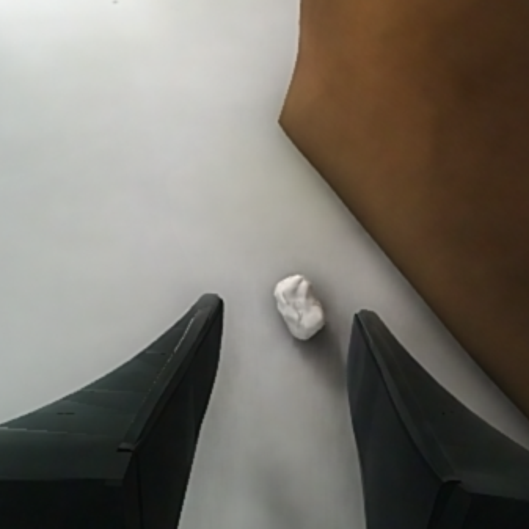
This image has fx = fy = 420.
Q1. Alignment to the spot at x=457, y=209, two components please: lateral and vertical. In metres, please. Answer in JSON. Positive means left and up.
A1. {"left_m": -0.048, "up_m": 0.034}

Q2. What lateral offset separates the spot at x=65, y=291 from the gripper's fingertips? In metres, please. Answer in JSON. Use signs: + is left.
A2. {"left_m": 0.079}

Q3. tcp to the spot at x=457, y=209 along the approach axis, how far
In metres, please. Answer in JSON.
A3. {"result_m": 0.006}

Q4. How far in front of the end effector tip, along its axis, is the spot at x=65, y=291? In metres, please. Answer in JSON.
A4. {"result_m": 0.025}

